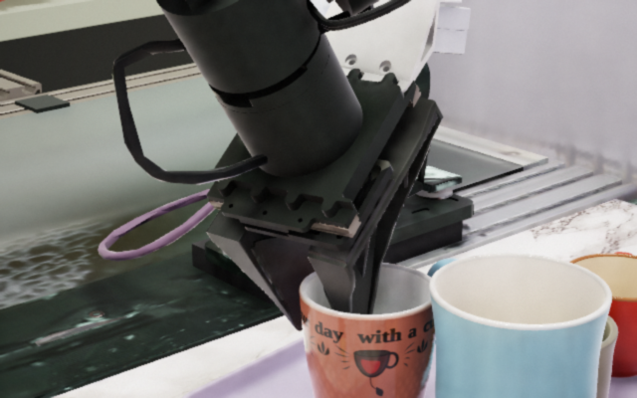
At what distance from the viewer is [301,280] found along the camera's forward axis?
2.175 feet

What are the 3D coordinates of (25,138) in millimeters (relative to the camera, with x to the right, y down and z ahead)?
(-272, -56, 1200)

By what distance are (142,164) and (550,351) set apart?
0.640ft

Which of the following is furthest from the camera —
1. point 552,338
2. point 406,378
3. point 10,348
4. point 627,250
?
point 627,250

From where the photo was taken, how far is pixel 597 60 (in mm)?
1072

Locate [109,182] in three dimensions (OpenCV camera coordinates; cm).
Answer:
(-17.4, -1.4, 107.8)

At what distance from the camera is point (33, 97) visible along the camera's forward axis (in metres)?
1.341

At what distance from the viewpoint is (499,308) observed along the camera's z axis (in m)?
0.635

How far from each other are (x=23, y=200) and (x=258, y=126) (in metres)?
0.513

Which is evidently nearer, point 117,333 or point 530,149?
point 117,333

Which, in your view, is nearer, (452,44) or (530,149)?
(452,44)

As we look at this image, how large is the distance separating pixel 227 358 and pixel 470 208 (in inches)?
10.02

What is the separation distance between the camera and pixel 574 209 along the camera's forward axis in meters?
1.009

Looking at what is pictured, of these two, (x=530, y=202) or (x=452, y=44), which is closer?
(x=452, y=44)

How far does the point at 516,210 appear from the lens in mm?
1005

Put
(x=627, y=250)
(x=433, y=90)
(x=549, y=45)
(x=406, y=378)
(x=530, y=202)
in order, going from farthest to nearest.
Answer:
(x=433, y=90) > (x=549, y=45) > (x=530, y=202) > (x=627, y=250) > (x=406, y=378)

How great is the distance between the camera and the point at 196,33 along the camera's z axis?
53.0 centimetres

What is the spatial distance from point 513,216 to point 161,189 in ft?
0.941

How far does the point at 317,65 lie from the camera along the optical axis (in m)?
0.561

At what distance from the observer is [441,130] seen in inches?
47.67

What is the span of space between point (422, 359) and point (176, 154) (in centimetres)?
56.9

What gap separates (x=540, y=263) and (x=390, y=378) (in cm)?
9.3

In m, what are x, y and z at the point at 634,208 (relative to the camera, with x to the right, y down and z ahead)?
(0.246, 0.007, 1.004)
